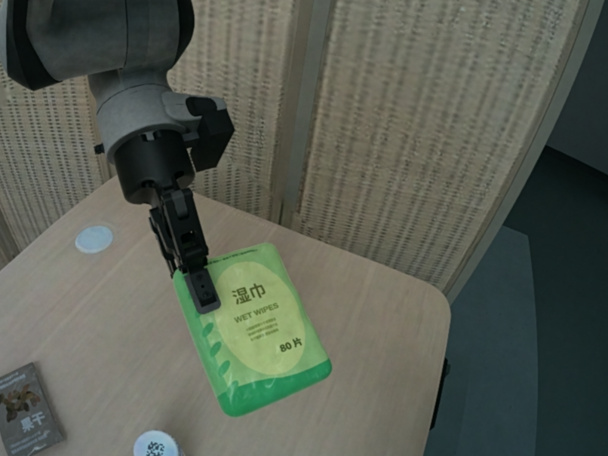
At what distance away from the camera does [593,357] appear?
4.717ft

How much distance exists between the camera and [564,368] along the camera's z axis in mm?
1385

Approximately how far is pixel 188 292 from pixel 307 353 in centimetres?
11.9

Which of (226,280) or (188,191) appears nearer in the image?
(188,191)

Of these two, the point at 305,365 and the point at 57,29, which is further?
the point at 305,365

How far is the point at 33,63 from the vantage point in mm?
226

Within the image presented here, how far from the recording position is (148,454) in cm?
27.5

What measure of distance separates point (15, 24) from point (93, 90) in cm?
16.0

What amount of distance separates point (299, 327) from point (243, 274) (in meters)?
0.071

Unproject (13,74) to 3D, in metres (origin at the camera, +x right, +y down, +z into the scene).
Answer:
(-0.237, -0.124, 0.231)

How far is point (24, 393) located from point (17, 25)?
416 mm

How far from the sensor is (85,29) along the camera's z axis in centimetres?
23.7

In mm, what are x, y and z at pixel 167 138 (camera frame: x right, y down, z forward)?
(-127, -83, 333)

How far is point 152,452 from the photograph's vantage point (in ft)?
0.909

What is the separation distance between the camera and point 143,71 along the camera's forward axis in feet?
1.063

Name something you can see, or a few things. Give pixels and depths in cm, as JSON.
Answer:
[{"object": "light blue round disc", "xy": [89, 241], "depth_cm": 57.9}, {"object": "brown snack packet", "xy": [38, 422], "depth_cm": 33.6}]

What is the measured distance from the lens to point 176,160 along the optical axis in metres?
0.333

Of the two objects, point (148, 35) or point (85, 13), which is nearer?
point (85, 13)
